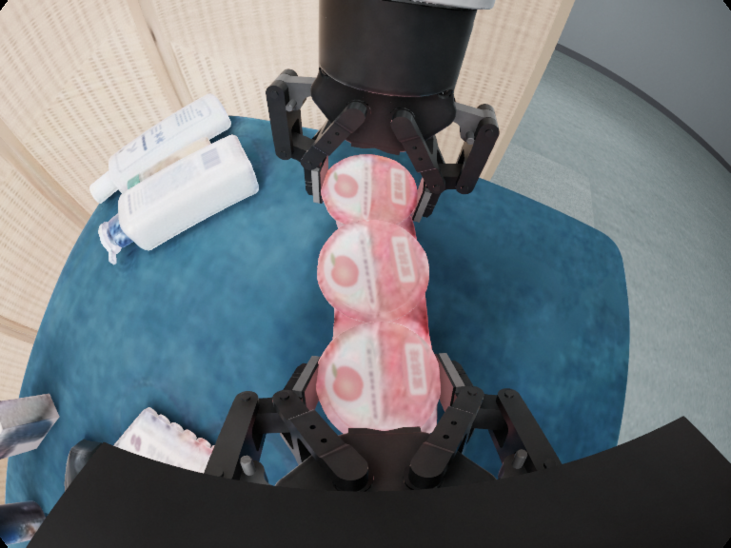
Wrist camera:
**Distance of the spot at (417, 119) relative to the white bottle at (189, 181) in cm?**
22.1 cm.

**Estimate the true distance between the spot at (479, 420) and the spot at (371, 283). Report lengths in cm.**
10.4 cm.

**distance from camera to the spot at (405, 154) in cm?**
34.7 cm.

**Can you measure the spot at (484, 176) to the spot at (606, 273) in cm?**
81.4 cm.

